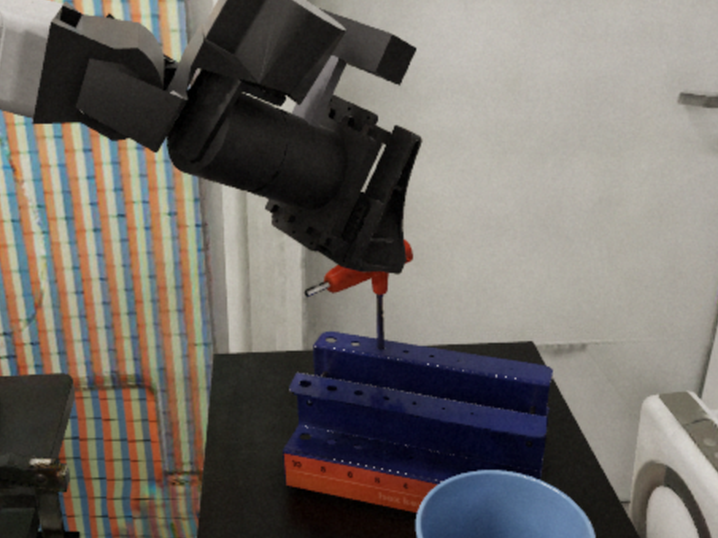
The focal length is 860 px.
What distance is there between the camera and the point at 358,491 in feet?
2.141

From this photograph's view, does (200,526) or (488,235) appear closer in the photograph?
(200,526)

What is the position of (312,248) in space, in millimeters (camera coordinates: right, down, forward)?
(-32, -14, 579)

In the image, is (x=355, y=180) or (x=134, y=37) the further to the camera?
(x=355, y=180)

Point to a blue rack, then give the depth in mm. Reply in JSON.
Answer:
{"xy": [439, 407], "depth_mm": 630}

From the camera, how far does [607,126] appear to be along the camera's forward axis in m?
1.630

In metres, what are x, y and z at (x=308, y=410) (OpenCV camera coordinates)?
(-0.039, 0.110, 0.678)

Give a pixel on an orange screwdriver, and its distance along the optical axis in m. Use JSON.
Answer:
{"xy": [340, 283], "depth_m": 0.630}

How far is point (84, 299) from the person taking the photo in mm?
1495

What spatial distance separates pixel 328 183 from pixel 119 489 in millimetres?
1310

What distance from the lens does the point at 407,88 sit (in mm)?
1558

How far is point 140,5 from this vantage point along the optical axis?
128.3 cm

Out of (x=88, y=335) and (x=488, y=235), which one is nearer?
(x=88, y=335)

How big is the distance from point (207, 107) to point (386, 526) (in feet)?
1.097

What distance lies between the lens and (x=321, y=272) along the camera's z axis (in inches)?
67.31

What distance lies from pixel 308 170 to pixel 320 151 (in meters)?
0.015

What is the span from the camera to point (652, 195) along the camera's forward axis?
1706 mm

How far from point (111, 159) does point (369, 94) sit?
473 mm

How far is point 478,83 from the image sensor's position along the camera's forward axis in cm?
156.7
